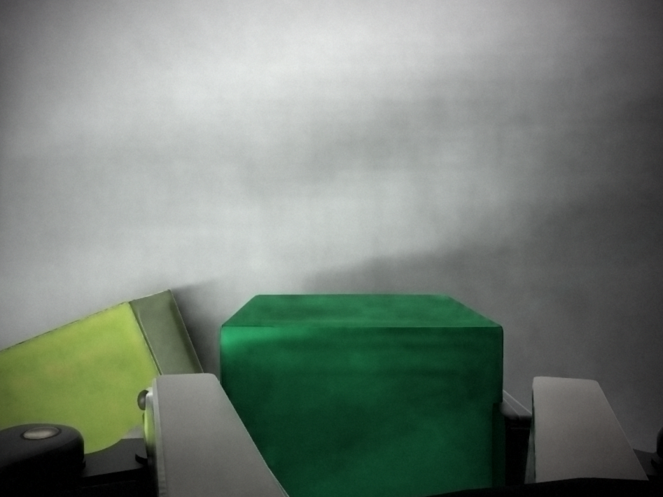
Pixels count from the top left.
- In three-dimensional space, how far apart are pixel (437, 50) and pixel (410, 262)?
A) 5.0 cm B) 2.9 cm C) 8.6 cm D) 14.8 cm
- C
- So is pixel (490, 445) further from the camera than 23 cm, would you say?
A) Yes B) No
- B
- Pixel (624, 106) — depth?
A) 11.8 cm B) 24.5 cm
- B
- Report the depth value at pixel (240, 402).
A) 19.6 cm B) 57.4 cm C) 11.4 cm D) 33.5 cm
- C
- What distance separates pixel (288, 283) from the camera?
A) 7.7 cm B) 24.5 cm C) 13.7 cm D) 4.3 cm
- B
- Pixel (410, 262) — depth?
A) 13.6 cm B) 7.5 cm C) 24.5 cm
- C
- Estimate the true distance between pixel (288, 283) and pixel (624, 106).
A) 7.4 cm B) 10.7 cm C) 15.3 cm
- C
